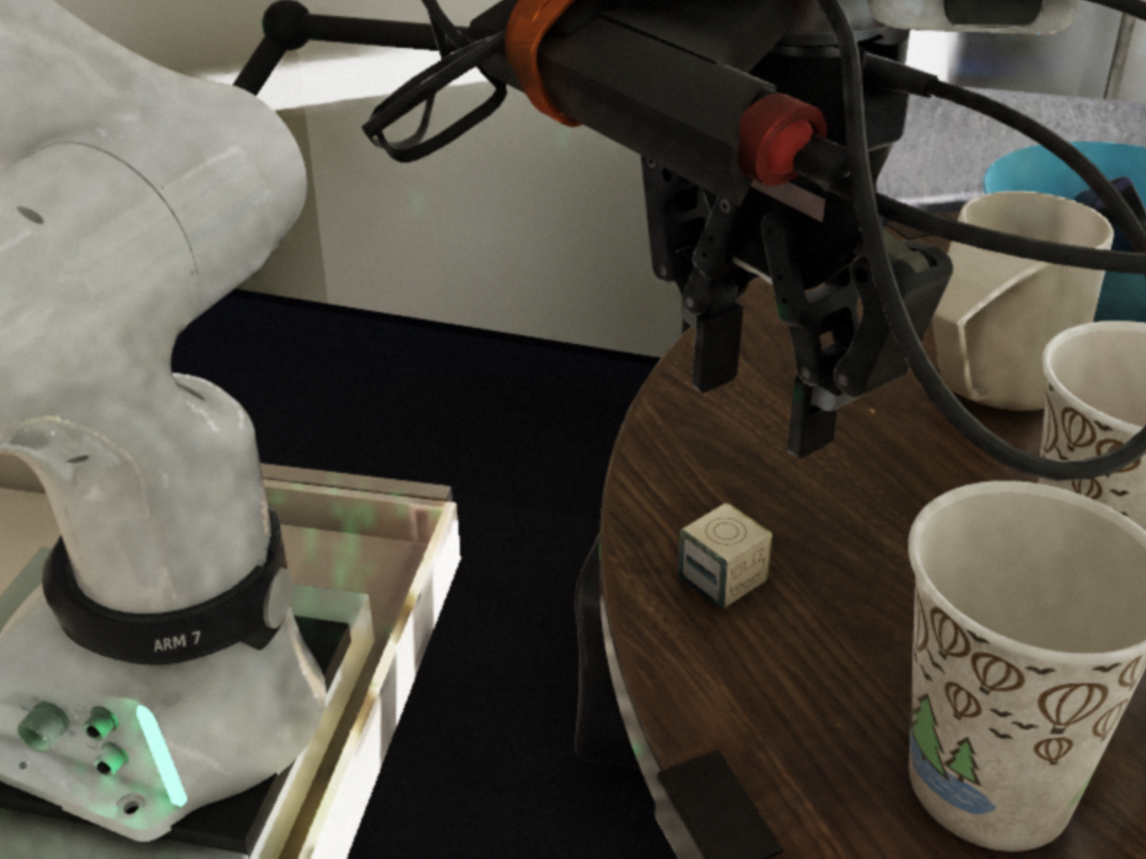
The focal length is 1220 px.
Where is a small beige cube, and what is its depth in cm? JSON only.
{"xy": [721, 550], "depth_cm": 55.0}
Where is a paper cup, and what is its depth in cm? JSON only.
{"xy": [1021, 724], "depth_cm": 40.7}
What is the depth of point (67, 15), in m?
0.585
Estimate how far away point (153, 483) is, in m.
0.605
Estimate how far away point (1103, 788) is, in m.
0.473
